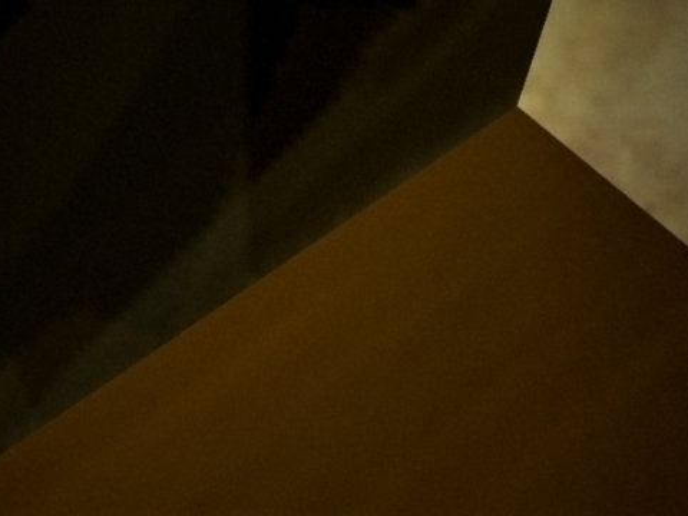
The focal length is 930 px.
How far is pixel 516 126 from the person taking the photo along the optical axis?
64.6 cm

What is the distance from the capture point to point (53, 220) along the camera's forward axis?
0.387 m

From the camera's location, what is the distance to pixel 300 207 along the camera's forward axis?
20.98 inches

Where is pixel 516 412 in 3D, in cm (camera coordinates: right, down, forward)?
(9.8, 8.7, 52.6)

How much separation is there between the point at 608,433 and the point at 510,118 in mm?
237

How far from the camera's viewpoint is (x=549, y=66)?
2.003 feet

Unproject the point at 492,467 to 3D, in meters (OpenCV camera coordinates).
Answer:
(0.081, 0.115, 0.506)

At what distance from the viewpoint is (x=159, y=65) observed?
0.367 metres

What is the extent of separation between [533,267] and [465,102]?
114 mm

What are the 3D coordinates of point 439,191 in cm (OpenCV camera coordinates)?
(6.3, -4.4, 60.9)

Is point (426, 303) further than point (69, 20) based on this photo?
Yes

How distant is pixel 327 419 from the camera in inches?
20.27

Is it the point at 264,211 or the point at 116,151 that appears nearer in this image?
the point at 116,151

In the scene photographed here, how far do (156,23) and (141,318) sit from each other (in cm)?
19.2

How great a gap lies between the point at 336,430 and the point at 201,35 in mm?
237

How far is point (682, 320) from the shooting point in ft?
1.864

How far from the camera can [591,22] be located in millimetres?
562

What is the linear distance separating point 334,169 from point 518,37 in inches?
5.99

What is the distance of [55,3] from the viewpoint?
310 mm

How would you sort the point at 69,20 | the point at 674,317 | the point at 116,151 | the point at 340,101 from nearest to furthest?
1. the point at 69,20
2. the point at 116,151
3. the point at 340,101
4. the point at 674,317

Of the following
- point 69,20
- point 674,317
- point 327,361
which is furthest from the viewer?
point 674,317

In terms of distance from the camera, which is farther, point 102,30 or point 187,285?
point 187,285
